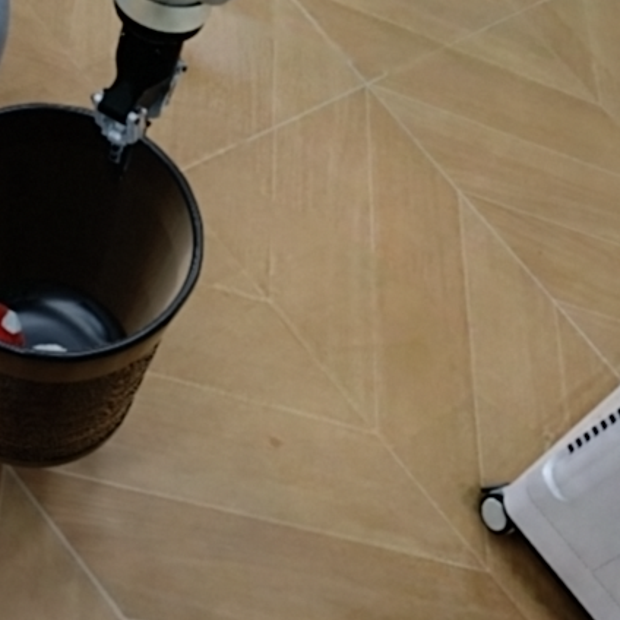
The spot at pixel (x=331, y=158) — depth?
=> 1.77 metres
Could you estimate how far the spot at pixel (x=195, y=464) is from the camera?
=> 1.42 metres
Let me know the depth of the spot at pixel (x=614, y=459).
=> 1.38 metres
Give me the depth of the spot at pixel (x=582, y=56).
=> 2.17 metres
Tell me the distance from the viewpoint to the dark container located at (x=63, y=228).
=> 1.21 metres
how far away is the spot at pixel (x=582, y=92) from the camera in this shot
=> 2.11 metres
